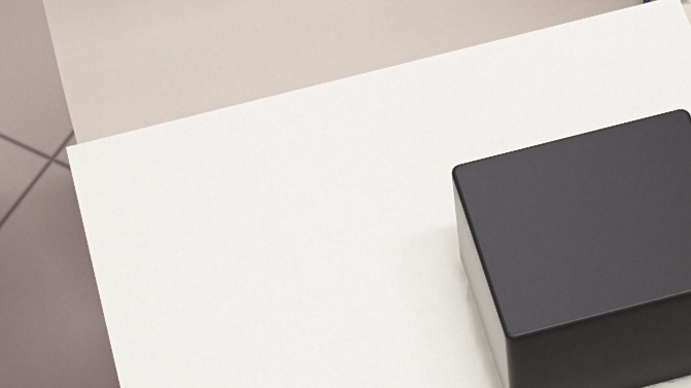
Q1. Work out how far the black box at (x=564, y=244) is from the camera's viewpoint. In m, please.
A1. 1.54 meters

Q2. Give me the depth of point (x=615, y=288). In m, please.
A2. 1.52 meters

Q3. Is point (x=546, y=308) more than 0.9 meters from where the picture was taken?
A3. yes

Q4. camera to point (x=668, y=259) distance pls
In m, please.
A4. 1.53 meters

